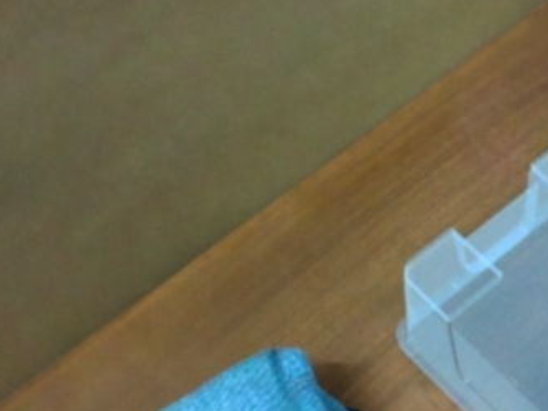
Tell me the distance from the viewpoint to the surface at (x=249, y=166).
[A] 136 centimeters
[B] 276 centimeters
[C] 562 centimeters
A
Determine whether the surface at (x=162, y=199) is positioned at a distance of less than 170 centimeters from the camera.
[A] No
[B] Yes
B
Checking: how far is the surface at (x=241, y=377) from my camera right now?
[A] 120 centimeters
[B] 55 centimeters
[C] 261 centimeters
A
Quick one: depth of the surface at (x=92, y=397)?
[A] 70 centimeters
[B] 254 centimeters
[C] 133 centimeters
C
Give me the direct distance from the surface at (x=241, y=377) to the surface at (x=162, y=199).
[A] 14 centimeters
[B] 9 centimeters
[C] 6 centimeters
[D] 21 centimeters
D
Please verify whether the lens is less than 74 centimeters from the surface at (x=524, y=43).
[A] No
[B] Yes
A
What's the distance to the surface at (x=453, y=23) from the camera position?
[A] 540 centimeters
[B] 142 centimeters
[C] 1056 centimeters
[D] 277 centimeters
B
